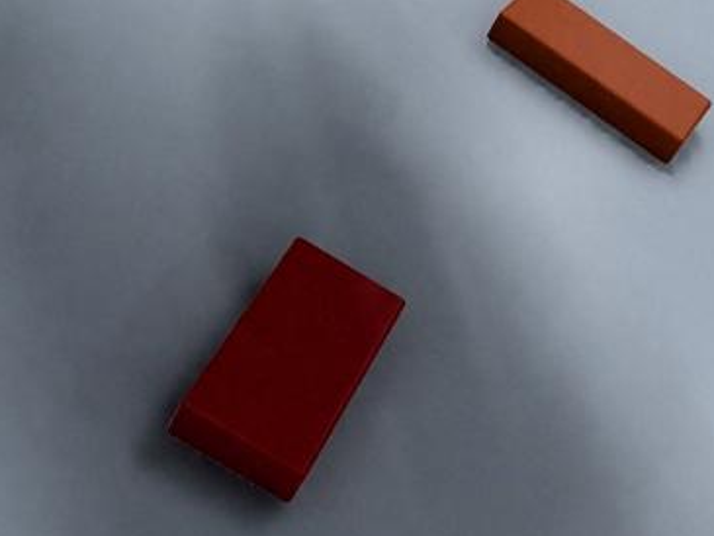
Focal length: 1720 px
Tell me the distance from the viewpoint to the spot at pixel (x=26, y=317). (in cm) A rough figure will do.

24cm

Measure how far the spot at pixel (x=677, y=327) and the orange domino at (x=609, y=69) are from each other. (in cm) A rough figure will do.

6cm

Do you think the orange domino at (x=609, y=69) or the red domino at (x=268, y=374) is closer to the camera?

The red domino

Tell me the distance from the camera to the spot at pixel (x=167, y=486). (in cm) A rough figure will do.

23cm

Say the depth of the spot at pixel (x=355, y=61). (in cm) A rough figure will do.

31cm

